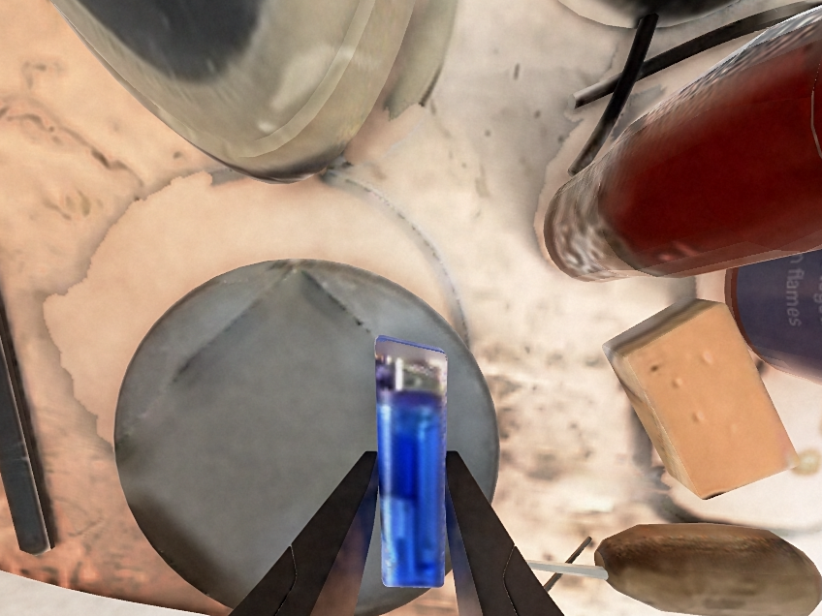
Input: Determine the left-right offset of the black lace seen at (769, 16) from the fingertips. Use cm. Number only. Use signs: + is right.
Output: 11.0
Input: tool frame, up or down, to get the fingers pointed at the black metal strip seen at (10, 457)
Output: down
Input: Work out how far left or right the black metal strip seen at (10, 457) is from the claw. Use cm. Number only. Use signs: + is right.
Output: -15.2
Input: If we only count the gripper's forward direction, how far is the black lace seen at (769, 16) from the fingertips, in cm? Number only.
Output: 4.6
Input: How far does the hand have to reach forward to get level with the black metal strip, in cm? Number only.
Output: 1.2
